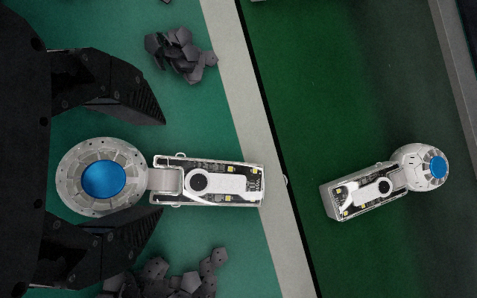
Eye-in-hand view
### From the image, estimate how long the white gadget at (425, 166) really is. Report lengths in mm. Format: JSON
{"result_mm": 165}

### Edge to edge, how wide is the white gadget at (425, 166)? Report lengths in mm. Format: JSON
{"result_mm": 49}

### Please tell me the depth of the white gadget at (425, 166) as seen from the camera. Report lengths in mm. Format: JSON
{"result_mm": 287}

